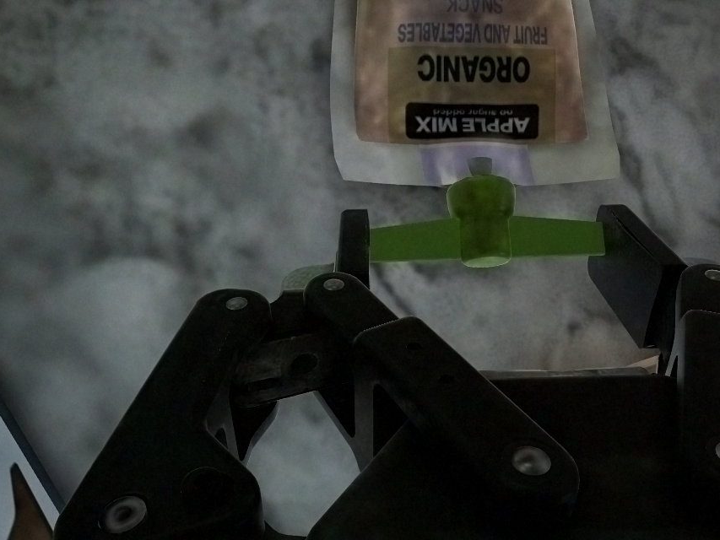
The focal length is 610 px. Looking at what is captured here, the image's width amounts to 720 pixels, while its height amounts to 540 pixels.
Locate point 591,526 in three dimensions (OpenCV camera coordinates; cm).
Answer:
(2.8, 3.1, 7.2)

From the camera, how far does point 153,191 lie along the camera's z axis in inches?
7.98

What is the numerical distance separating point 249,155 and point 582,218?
0.115 metres

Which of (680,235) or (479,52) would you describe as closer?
(479,52)

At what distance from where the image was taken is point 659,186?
8.20 inches

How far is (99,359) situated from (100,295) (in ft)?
0.066

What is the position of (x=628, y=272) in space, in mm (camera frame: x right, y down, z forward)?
(64, 1, 142)

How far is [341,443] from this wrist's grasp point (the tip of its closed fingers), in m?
0.081

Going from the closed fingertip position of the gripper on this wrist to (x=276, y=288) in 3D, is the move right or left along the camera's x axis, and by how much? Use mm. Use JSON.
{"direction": "left", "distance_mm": 60}

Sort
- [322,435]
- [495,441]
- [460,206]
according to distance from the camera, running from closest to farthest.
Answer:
[495,441] < [460,206] < [322,435]

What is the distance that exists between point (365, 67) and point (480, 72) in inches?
1.24

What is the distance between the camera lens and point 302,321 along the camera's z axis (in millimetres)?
118

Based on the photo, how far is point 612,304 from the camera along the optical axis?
15.3 centimetres

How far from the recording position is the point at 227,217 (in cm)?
20.2

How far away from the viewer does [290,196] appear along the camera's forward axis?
0.669 feet

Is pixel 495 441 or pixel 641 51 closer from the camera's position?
pixel 495 441

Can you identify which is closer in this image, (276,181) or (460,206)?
(460,206)

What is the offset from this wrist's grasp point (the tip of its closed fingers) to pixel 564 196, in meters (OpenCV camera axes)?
(0.038, -0.014, 0.037)

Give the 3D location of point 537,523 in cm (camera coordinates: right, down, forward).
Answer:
(2.0, 2.9, 6.9)

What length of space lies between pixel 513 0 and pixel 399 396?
0.125m

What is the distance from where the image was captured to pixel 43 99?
0.674 ft

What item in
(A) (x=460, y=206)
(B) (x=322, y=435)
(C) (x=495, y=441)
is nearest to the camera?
(C) (x=495, y=441)

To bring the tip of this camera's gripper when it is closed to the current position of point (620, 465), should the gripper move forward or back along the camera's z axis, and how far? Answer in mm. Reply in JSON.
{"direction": "back", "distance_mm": 89}

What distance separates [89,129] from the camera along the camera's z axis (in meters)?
0.205

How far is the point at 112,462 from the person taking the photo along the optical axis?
0.080 m

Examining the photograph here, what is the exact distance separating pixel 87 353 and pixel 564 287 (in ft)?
0.515
